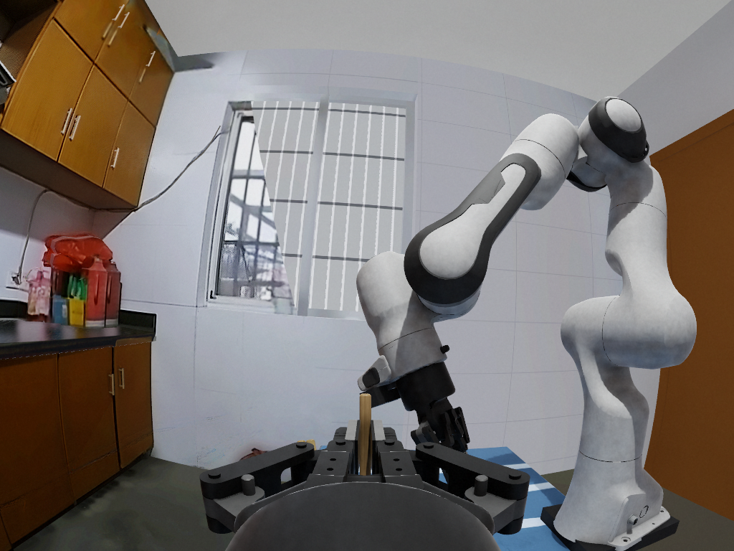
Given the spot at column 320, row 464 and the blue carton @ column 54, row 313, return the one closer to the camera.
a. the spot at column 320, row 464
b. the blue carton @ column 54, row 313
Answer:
a
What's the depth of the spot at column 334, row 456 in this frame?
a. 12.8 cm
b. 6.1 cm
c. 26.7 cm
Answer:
a
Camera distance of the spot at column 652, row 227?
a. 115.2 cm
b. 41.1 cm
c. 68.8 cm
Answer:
b
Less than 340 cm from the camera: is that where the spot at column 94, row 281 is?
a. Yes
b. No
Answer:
a
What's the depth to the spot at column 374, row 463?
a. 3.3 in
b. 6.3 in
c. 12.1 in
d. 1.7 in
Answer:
b
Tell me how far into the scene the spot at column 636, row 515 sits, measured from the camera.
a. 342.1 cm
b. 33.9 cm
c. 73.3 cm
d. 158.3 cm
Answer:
b
